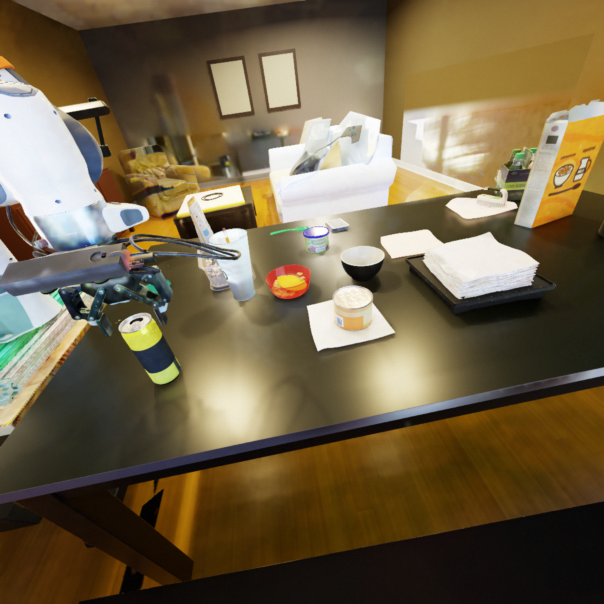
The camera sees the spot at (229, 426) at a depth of 0.458 m.
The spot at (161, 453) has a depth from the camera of 0.435 m.
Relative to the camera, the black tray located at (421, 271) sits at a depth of 0.704 m.
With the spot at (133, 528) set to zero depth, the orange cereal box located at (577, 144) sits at 0.129 m.
